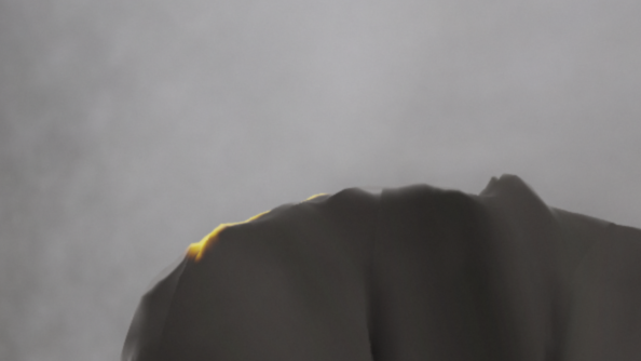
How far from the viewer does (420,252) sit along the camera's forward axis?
16.0 cm

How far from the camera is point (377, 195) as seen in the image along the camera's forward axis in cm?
17.3

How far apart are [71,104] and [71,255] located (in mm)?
41

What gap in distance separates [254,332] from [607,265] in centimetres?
6.0

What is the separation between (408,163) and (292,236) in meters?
0.10

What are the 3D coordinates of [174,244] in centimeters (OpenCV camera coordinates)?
(-3.9, 1.7, 25.8)

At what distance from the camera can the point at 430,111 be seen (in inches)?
10.01

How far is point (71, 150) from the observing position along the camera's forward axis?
26.4 cm

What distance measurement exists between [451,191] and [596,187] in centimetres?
9.0

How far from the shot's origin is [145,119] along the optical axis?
26.3 centimetres

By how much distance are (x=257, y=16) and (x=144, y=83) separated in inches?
1.40

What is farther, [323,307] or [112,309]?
[112,309]

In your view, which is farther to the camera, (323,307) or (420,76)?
(420,76)

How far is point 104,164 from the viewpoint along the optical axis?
263mm

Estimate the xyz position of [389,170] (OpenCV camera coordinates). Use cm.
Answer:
(1.8, -0.3, 25.4)

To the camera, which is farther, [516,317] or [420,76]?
[420,76]

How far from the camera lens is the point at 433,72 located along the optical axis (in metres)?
0.26

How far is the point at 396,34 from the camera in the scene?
25.8cm

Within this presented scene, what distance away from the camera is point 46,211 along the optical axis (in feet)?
0.86

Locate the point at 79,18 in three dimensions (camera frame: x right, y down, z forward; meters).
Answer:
(-0.066, -0.044, 0.268)

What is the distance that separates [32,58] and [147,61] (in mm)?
32
